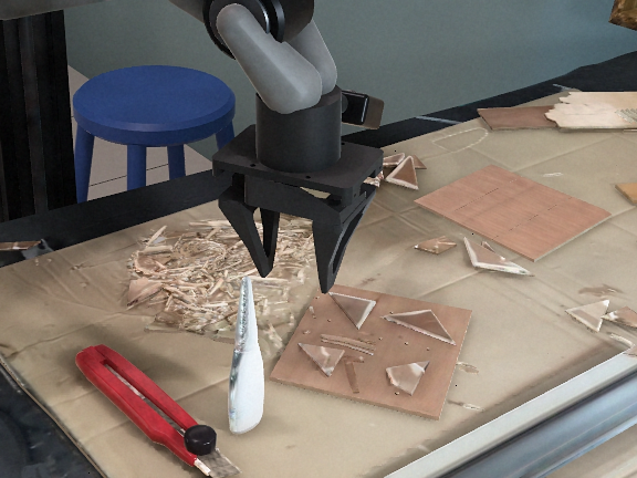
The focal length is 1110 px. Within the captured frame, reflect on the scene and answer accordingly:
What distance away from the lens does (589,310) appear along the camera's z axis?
88.9 cm

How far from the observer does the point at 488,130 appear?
1196 mm

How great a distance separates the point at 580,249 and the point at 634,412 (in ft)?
0.815

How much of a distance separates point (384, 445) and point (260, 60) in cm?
26.5

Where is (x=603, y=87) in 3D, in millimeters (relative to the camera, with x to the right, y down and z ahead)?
(336, -178, 1326)

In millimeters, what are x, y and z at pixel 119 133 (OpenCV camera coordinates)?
(-347, -185, 1936)

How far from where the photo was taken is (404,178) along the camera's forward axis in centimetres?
107.4

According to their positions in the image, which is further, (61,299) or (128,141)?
(128,141)

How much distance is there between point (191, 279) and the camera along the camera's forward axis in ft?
2.983

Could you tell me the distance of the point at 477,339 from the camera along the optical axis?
854 mm

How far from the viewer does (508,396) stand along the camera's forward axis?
0.794 metres

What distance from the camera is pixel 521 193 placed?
1.062m

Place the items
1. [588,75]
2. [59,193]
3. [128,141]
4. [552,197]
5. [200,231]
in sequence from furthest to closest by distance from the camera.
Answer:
[128,141] → [588,75] → [59,193] → [552,197] → [200,231]

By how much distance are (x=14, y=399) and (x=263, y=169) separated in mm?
239

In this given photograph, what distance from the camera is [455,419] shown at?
2.520 feet

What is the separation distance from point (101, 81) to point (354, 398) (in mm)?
1442

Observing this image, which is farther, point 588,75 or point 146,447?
point 588,75
